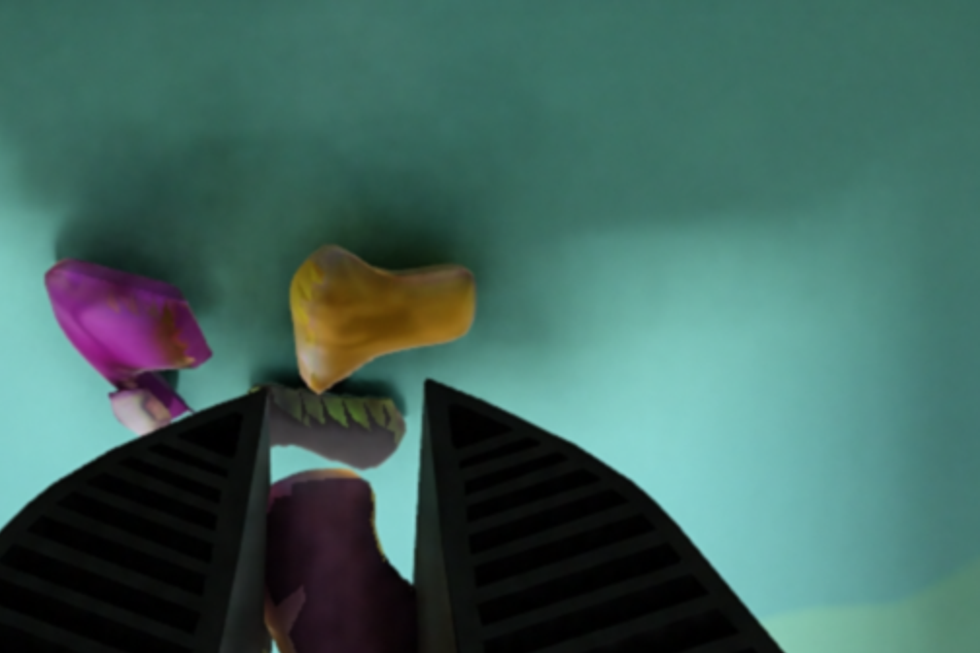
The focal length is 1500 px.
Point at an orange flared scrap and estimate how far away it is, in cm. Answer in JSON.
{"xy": [335, 344], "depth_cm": 15.5}
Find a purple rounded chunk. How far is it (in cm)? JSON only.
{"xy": [333, 564], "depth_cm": 11.6}
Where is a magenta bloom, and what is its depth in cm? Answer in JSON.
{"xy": [123, 346], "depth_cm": 15.6}
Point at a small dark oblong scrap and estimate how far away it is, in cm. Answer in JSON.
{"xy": [358, 444], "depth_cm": 17.0}
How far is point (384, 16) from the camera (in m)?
0.14
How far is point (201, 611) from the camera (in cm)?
9.3
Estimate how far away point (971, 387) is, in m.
0.17
